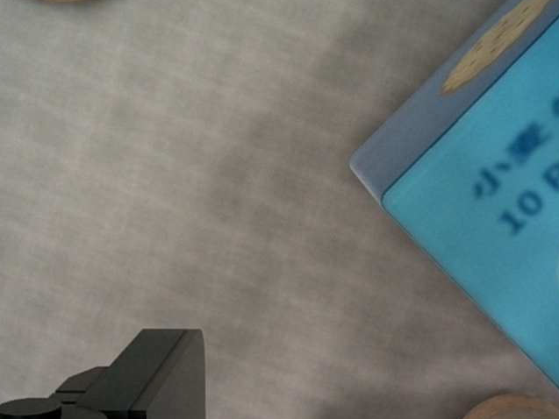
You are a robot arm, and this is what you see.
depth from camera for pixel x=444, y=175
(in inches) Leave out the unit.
5.9

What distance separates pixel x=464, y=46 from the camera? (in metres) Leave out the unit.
0.188

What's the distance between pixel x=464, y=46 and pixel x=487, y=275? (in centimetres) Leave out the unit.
5.4

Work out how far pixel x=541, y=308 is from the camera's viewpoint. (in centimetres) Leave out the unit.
15.1

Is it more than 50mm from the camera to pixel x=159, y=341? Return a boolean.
True

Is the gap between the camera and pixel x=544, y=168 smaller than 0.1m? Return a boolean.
False

